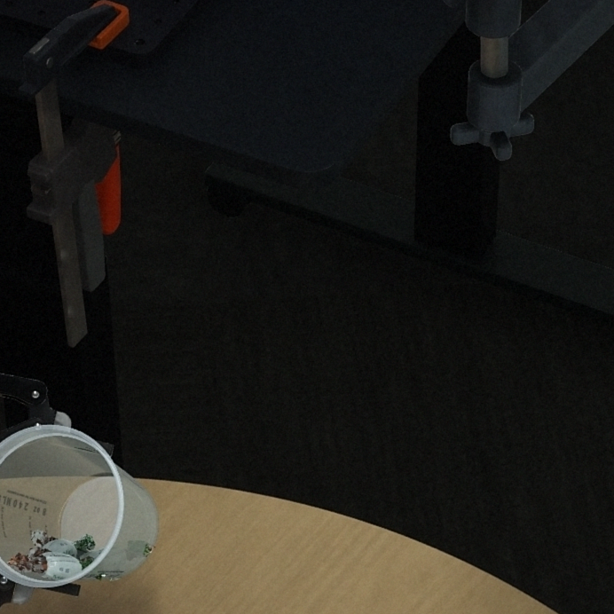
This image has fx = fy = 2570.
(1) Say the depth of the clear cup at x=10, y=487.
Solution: ~4.9 feet
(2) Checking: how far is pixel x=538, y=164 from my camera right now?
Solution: ~10.1 feet
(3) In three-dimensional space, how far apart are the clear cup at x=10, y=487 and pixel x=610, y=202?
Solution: ~5.3 feet
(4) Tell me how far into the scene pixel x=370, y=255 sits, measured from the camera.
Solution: ~9.7 feet
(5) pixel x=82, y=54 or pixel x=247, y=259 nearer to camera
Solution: Pixel x=82, y=54
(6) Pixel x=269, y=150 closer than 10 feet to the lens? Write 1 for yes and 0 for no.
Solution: 1
